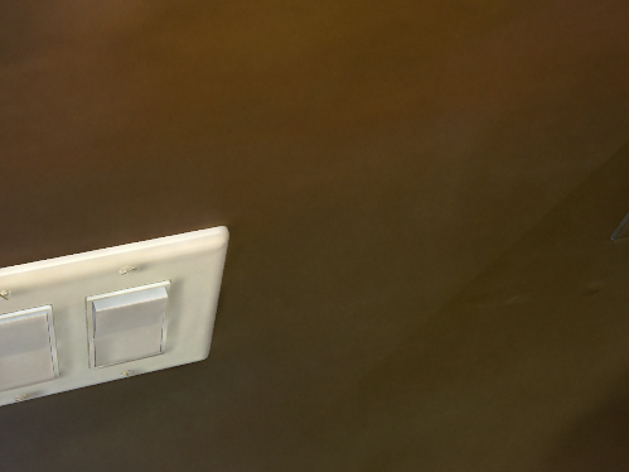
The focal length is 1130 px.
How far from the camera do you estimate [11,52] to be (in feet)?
1.018

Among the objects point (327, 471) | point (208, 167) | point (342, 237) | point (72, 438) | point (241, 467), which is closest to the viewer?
point (208, 167)

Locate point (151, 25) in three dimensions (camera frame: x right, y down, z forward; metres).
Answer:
(-0.046, -0.059, 0.319)

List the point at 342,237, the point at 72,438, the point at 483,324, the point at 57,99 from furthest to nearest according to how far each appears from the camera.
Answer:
the point at 483,324, the point at 72,438, the point at 342,237, the point at 57,99

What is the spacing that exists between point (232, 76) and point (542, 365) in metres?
0.417

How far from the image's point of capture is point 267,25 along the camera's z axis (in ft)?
1.098

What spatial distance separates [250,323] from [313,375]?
94mm

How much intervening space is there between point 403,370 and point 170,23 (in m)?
0.355

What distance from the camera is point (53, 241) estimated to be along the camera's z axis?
1.317 ft

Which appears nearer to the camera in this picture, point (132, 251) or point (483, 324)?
point (132, 251)

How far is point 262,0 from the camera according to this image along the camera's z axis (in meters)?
0.324

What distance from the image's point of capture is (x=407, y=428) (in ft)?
2.415

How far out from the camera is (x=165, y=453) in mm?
631

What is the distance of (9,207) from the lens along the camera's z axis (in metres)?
0.375

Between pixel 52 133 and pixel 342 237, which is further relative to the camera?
pixel 342 237

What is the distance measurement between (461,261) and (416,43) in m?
0.183

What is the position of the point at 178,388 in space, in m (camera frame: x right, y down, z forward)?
(-0.067, 0.074, 0.554)

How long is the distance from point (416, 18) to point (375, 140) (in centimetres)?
6.6

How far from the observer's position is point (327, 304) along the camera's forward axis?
0.524 m

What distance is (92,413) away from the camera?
0.548 metres

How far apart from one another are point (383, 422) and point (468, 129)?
12.77 inches

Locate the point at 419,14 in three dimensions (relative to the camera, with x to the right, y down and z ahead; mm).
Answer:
(33, -69, 353)

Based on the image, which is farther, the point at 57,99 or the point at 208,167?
the point at 208,167
